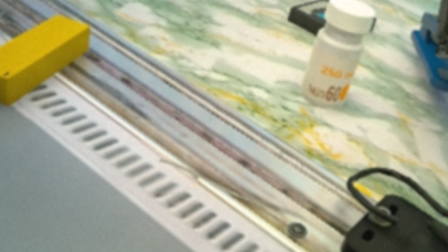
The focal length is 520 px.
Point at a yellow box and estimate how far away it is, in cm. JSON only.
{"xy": [5, 74], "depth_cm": 33.2}
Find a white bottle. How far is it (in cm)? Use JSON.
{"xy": [337, 64], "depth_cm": 43.1}
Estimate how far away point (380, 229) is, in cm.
31.0
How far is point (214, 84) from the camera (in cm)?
43.9
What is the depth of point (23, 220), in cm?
27.1
